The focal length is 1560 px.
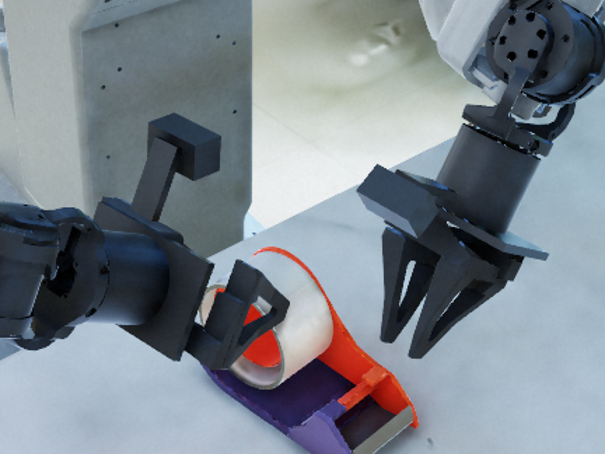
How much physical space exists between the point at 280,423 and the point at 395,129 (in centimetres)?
164.5

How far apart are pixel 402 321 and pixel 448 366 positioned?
0.11 meters

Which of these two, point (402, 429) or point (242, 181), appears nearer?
point (402, 429)

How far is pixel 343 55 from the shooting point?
2.88 metres

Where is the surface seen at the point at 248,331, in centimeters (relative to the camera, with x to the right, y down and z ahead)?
(-3.4, 6.6, 99.1)

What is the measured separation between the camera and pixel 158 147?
0.95 metres

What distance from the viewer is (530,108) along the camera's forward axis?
1010mm

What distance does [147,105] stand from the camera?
1408 millimetres

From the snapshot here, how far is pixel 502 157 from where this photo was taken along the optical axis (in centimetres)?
99.6

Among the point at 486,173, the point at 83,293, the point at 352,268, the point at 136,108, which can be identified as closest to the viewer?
the point at 83,293

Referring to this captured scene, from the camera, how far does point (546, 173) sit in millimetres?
1336

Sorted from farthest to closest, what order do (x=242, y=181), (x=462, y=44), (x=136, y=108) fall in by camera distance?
(x=242, y=181) → (x=136, y=108) → (x=462, y=44)

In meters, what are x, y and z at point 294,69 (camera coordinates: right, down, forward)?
(-0.014, -0.287, 2.837)

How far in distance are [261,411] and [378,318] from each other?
139 mm

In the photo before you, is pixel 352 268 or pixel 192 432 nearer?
pixel 192 432

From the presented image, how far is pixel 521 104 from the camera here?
1007mm

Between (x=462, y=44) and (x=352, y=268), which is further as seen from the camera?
(x=352, y=268)

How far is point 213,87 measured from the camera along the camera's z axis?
144.3 centimetres

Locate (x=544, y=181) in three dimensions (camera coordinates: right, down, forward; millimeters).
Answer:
(205, -39, 1326)

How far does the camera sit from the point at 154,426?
1093 mm

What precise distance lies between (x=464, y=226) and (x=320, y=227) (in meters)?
0.29

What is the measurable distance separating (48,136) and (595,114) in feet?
1.66

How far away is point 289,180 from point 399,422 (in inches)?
59.88
